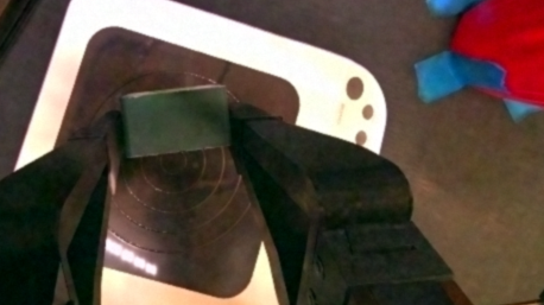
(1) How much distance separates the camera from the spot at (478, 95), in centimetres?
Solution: 26.9 centimetres
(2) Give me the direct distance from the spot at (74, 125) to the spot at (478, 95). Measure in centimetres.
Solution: 24.5 centimetres
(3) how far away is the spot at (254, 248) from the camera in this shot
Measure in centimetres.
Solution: 20.0 centimetres
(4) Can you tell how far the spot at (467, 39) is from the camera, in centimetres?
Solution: 24.0 centimetres
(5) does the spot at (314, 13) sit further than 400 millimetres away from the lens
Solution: no
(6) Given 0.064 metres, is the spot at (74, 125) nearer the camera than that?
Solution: no
